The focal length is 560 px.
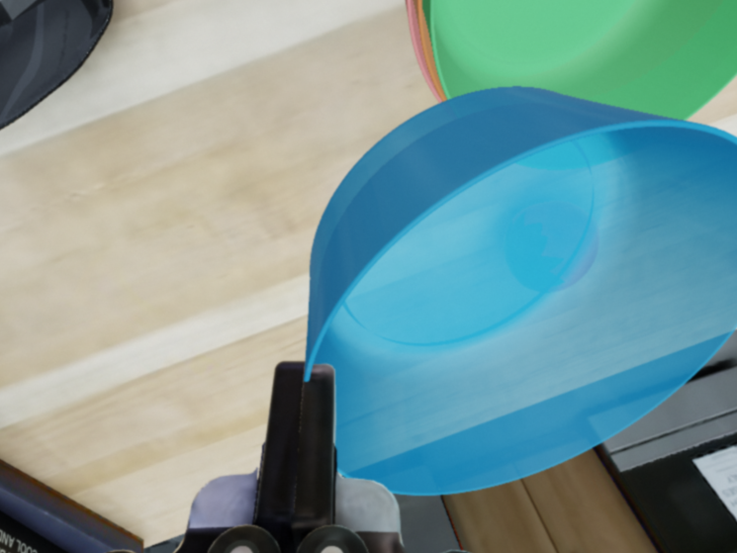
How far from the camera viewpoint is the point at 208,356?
299 millimetres

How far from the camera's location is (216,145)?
0.742 ft

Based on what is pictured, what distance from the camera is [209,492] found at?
9.9cm

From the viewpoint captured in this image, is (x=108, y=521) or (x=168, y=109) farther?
(x=108, y=521)

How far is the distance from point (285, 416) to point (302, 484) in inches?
0.59

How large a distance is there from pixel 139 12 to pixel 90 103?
0.037 metres

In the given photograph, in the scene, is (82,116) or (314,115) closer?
(82,116)

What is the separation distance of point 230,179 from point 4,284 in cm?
10.8

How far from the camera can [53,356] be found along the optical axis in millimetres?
271

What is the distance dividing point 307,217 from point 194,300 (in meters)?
0.070

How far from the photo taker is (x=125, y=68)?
0.199 m

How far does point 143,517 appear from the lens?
38.3cm

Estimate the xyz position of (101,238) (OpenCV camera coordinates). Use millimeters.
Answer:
(-114, -16, 238)

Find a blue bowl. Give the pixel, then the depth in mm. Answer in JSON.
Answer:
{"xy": [536, 288], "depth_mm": 186}

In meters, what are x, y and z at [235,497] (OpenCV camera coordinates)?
(-0.024, 0.040, 0.098)

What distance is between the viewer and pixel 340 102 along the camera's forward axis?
0.229m

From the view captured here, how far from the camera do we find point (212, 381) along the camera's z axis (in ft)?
1.024
